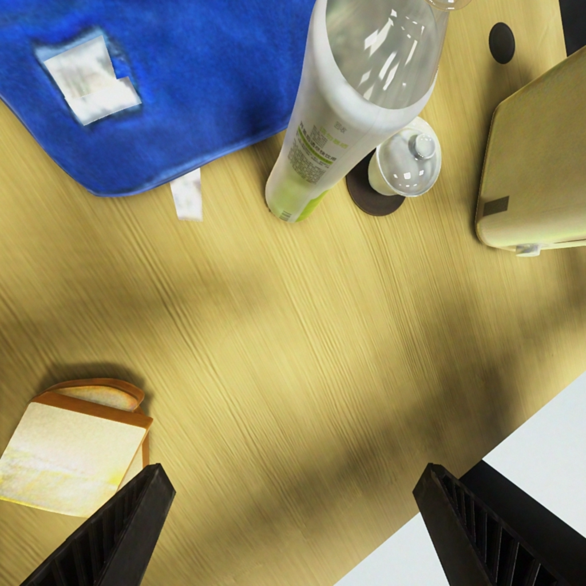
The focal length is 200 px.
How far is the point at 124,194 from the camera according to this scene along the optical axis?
0.665 feet

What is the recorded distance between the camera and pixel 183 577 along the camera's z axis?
25.6 cm

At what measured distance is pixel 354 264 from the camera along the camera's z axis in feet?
0.918

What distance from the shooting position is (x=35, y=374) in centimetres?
20.1

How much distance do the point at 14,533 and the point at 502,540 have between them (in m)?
0.424

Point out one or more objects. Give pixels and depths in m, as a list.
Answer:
- bread slice (103, 391): 0.191 m
- water bottle (351, 44): 0.073 m

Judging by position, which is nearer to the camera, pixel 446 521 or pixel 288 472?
pixel 446 521

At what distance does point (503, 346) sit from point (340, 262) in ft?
1.211

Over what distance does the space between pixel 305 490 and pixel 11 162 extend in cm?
50.9

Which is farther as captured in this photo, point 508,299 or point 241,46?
point 508,299

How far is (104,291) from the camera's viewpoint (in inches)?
8.27

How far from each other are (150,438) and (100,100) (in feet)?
1.113

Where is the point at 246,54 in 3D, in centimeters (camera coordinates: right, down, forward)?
(-4.6, -23.3, 19.3)

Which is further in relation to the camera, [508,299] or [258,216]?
[508,299]

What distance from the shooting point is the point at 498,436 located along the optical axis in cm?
38.7

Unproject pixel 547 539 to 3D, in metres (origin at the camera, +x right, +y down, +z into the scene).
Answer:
(0.438, 0.425, 0.341)

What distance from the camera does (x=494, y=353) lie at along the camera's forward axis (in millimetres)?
365

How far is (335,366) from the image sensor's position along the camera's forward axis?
28.6 centimetres
